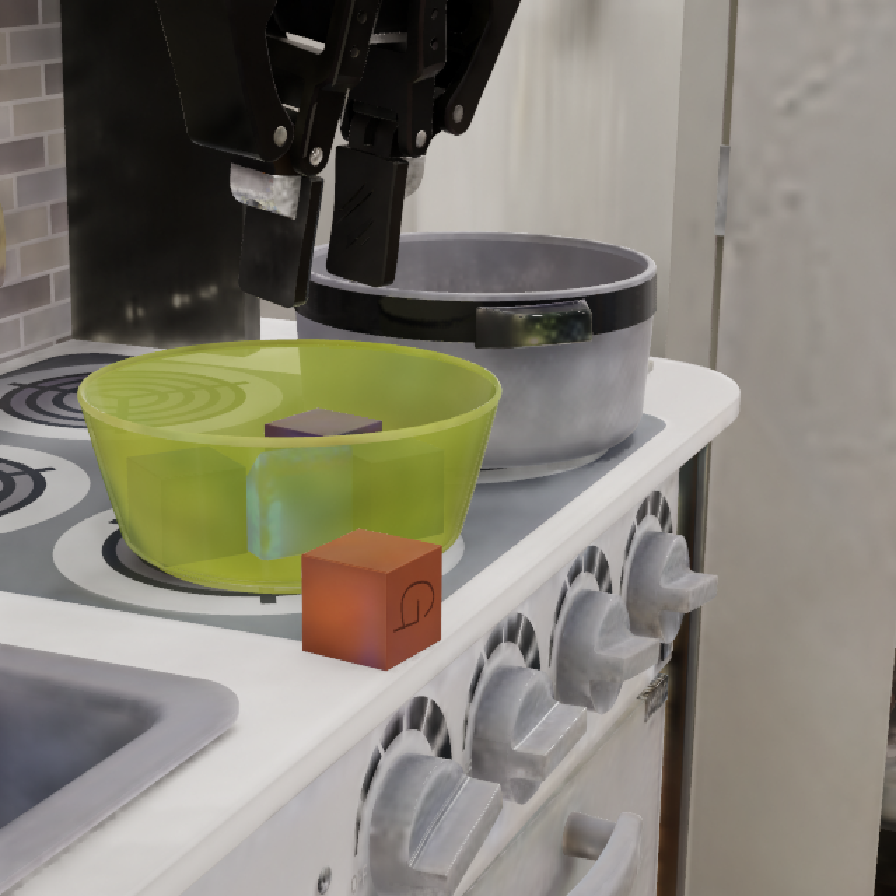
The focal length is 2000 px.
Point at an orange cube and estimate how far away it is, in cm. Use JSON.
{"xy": [388, 577], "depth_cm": 47.9}
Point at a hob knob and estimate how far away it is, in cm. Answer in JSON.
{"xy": [536, 723], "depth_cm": 59.3}
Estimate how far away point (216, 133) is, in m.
0.532
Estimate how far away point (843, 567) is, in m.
1.140
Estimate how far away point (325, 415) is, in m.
0.606
